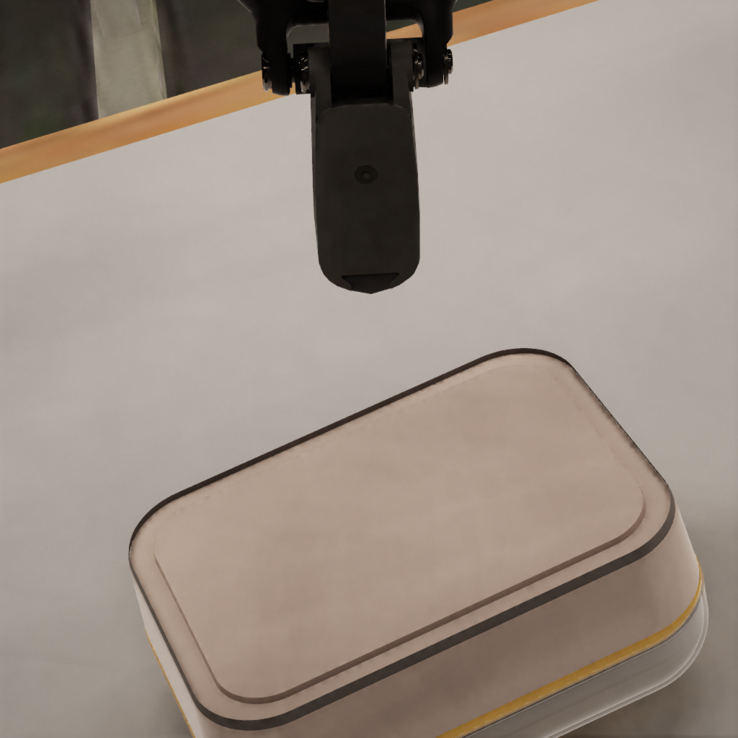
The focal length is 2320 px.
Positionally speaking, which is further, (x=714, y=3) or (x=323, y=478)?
(x=714, y=3)

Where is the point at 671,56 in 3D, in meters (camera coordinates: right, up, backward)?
(0.104, 0.107, -0.797)

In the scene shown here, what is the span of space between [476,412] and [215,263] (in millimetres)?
193

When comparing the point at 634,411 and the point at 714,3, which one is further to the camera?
the point at 714,3

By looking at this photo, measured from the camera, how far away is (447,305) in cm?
72.2

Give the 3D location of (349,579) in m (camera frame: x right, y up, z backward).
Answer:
(-0.005, -0.051, -0.560)

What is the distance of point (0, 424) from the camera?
728 mm

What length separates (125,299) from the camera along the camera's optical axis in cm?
76.3

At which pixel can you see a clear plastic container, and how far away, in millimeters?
(617, 694), 566 millimeters

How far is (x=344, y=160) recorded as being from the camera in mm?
457

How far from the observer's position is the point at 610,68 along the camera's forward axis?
800mm

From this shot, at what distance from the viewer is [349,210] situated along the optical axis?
0.465 m

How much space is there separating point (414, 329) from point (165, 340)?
0.083 m

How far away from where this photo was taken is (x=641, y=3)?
0.827 meters

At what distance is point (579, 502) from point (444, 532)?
0.034m

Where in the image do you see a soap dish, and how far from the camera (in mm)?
(488, 572), 552 mm

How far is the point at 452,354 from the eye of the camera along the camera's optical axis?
2.307 ft

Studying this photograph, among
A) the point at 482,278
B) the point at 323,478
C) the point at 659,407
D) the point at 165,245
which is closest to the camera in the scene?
the point at 323,478

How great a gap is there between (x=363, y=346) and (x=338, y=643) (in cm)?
18.5
